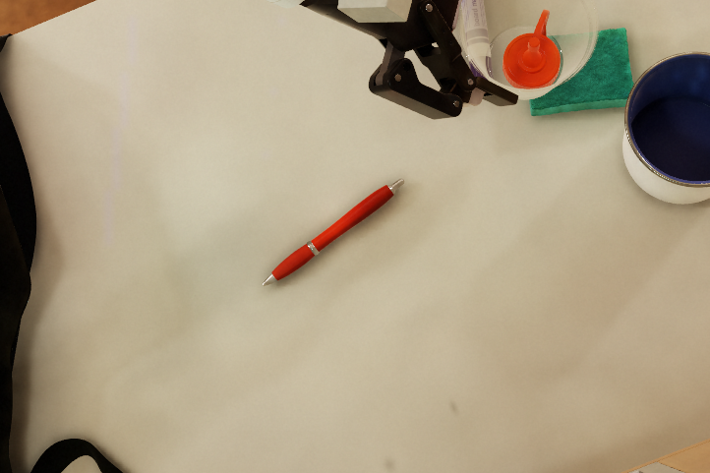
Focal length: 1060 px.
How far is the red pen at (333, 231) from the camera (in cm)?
82.5
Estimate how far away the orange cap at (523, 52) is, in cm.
74.6
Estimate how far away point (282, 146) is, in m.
0.857
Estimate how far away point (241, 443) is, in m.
0.810
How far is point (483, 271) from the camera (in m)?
0.814
